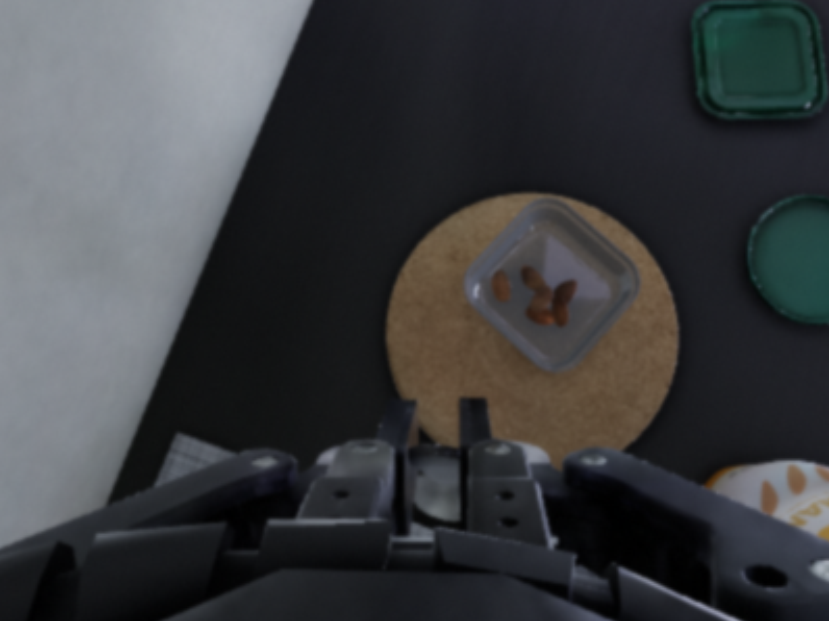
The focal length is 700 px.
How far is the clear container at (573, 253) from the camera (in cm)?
42.3
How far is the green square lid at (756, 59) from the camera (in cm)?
49.2
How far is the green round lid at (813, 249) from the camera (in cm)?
47.8
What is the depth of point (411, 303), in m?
0.447
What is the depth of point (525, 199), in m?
0.461
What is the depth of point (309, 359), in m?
0.450
